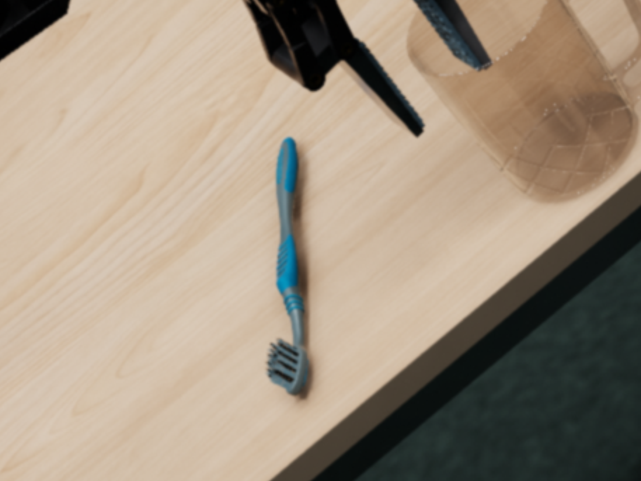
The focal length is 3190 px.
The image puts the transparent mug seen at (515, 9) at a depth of 5 feet.
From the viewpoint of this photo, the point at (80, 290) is 6 feet away.
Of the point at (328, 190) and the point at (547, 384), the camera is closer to the point at (328, 190).
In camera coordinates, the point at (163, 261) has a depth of 5 feet.
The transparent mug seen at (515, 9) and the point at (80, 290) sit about 1 foot from each other.
